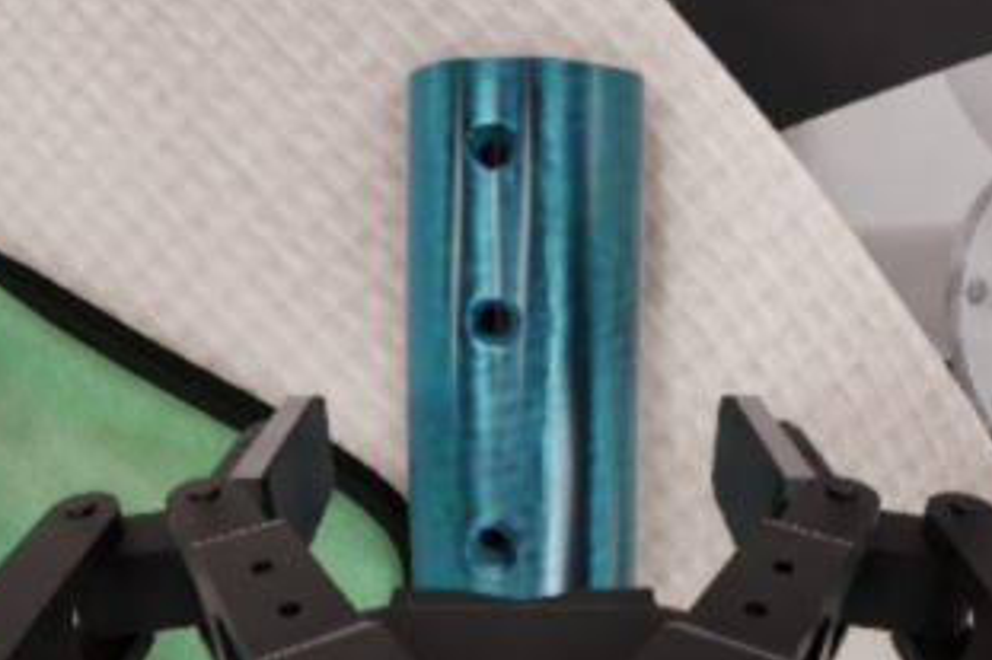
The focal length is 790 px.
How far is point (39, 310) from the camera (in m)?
0.192
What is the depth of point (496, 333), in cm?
19.0
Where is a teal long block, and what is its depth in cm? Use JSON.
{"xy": [569, 374], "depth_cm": 17.8}
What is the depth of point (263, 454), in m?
0.123
